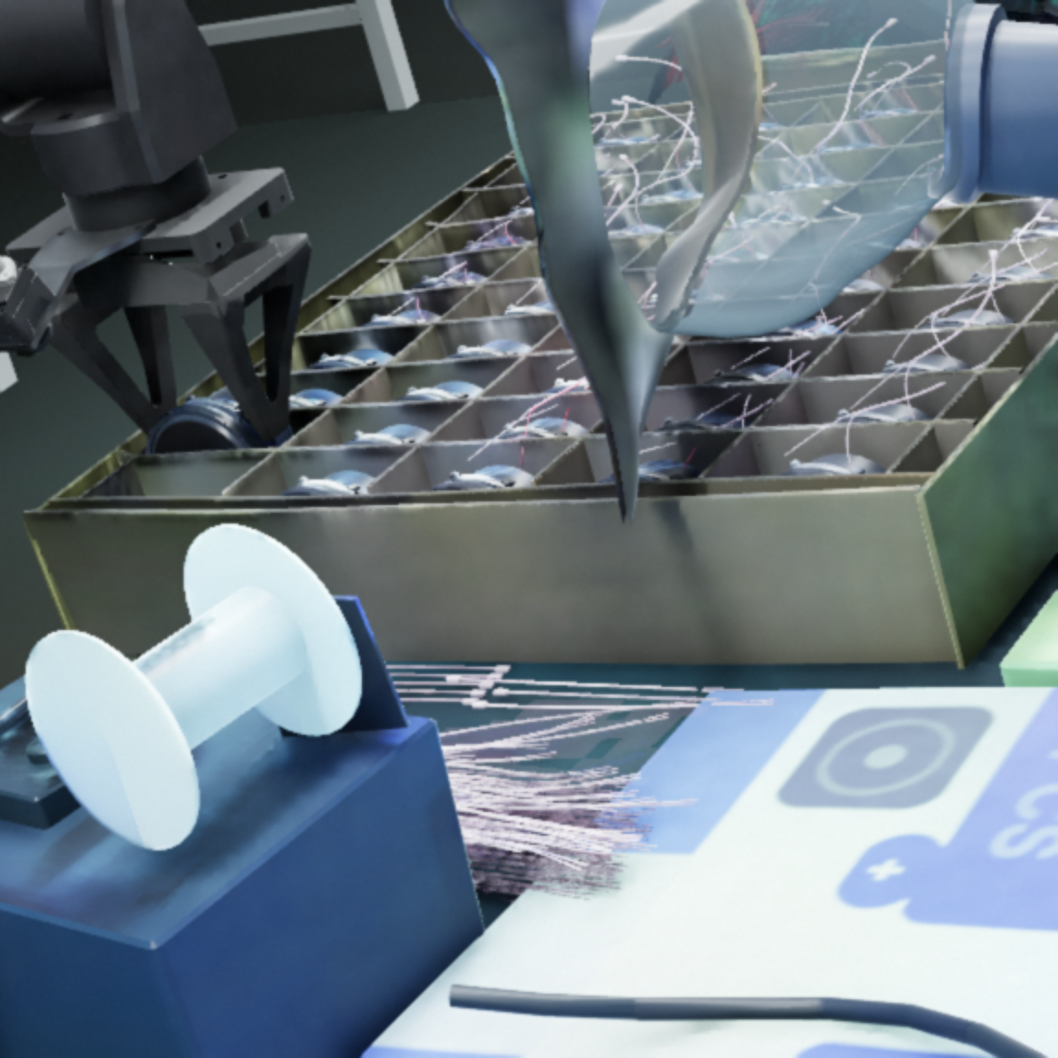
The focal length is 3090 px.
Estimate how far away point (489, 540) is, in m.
1.11
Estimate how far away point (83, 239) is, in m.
1.20
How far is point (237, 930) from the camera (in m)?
0.86
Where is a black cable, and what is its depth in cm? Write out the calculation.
Pixel: (594, 1011)
Endpoints: (451, 985), (1006, 1035)
Size in the image = √((1006 - 451)² + (1035 - 985)²) = 557 px
Actual size ≈ 15.7 cm
Depth = focal length × actual size / size in the image = 3090 × 15.7 / 557 = 87.1 cm
